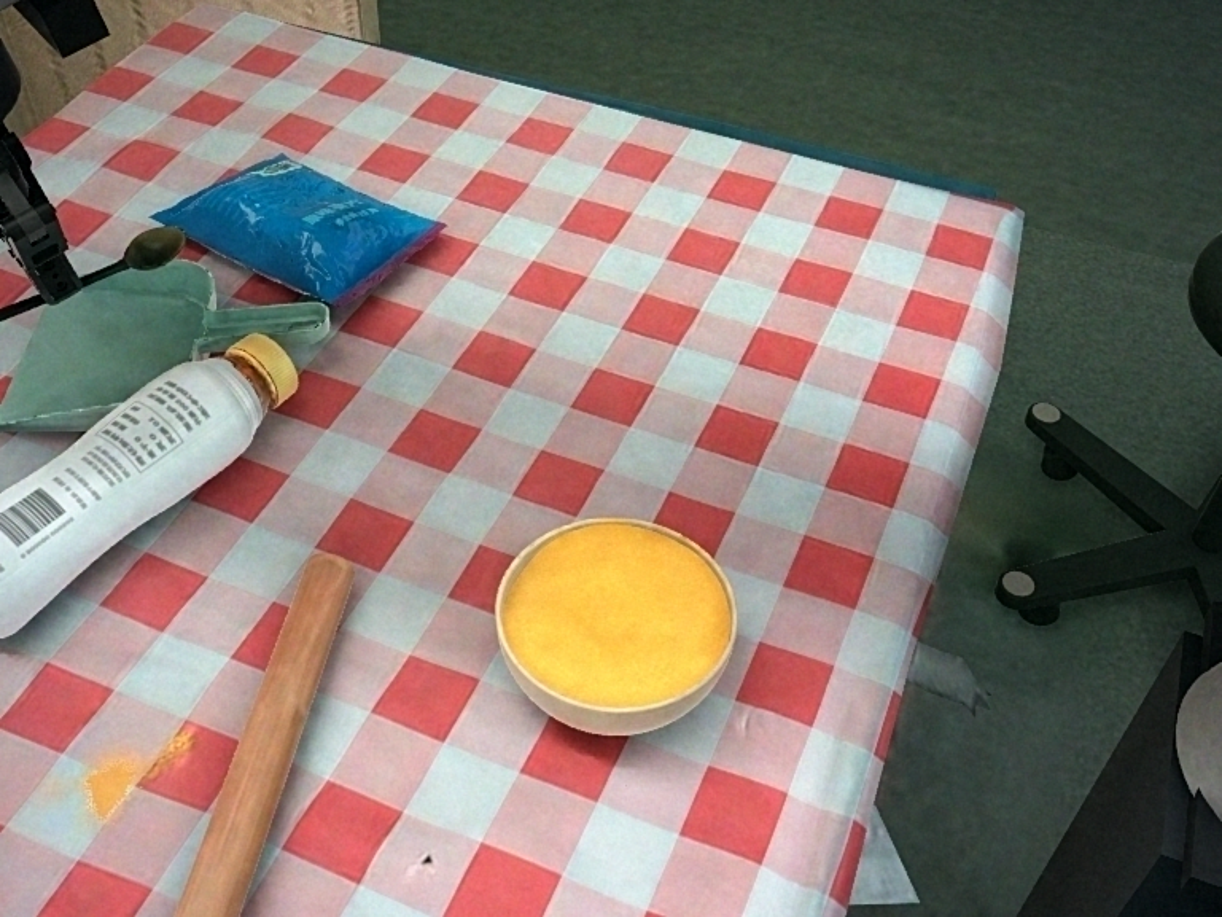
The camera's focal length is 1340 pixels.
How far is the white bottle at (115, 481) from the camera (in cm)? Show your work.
Real span ≈ 5.4 cm
Endpoints: (81, 438), (146, 521)
Span in pixels = sqrt((146 - 81)^2 + (521 - 438)^2) = 105 px
Depth = focal length * real span / span in pixels = 1340 * 5.4 / 105 = 68.9 cm
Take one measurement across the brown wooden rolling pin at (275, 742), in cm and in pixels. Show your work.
Real span ≈ 2.5 cm
Endpoints: (243, 731), (295, 750)
Span in pixels = sqrt((295 - 243)^2 + (750 - 731)^2) = 55 px
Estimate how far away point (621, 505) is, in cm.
75.7
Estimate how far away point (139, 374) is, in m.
0.810
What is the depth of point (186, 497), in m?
0.746
